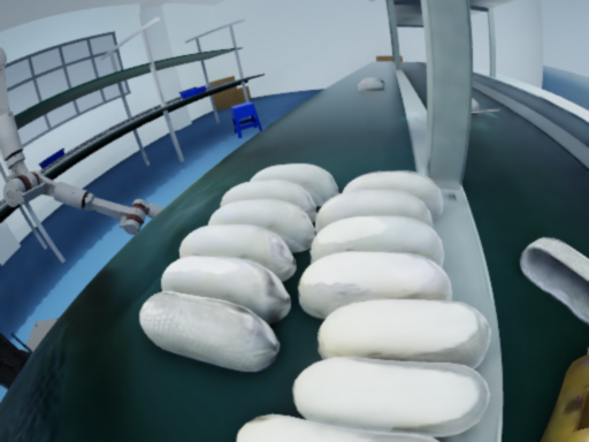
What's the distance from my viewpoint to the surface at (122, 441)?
8.7 centimetres
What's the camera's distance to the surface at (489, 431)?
6.9 centimetres
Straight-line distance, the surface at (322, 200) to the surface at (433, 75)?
16.1 centimetres
